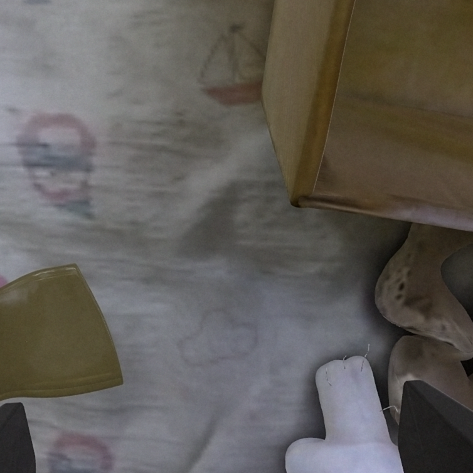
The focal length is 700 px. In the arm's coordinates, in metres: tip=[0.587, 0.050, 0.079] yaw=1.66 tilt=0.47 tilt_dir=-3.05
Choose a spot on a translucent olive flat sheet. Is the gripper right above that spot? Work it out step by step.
Translucent olive flat sheet: pixel (61, 345)
Where the gripper would land: (209, 337)
Offset right in the image ≈ -0.042 m
Offset up in the image ≈ 0.001 m
Image right, in the arm's axes = (cos(yaw), sin(yaw)) = (cos(1.66), sin(1.66)) = (-0.089, 0.996)
Image up, in the arm's axes = (-sin(yaw), cos(yaw)) = (-0.996, -0.089)
Move = offset right · image right + offset up · image up = -0.042 · (-0.089, 0.996) + 0.001 · (-0.996, -0.089) = (0.003, -0.042) m
Target = tip + move = (0.587, 0.050) + (0.003, -0.042) = (0.590, 0.008) m
Length of the move = √(0.003² + (-0.042)²) = 0.042 m
Lined up (within 0.02 m)? 0.042 ≥ 0.02, so no
